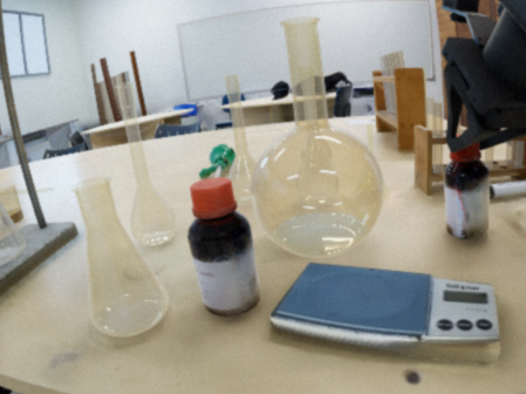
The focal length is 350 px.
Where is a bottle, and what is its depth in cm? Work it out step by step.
Position in the image: (232, 270)
Edge pixels: (195, 269), (256, 260)
Span in pixels = √((256 - 195)² + (269 - 260)²) = 62 px
Actual span ≈ 4.4 cm
Depth = focal length × actual span / span in pixels = 350 × 4.4 / 62 = 24.8 cm
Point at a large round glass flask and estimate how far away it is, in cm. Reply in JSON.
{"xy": [292, 196], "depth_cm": 28.2}
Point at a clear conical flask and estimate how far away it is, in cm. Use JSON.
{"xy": [4, 244], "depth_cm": 33.8}
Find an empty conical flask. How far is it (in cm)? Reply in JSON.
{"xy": [130, 300], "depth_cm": 23.0}
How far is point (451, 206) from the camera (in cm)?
30.5
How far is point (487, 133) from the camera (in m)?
0.212
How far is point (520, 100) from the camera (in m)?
0.185
